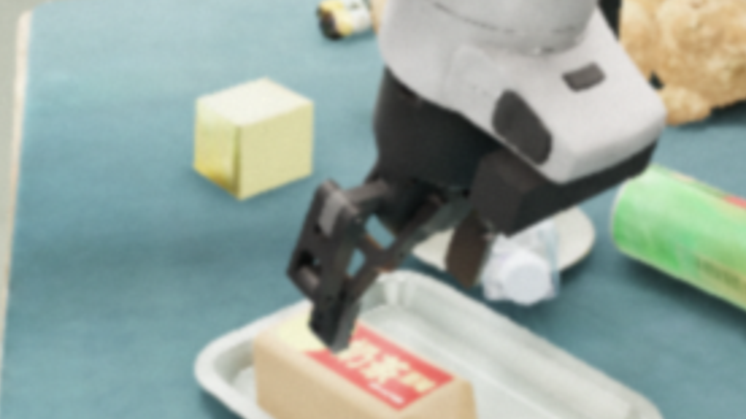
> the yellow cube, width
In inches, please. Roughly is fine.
Best guess: 4 in.
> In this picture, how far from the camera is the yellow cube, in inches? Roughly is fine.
It's roughly 43 in from the lens.
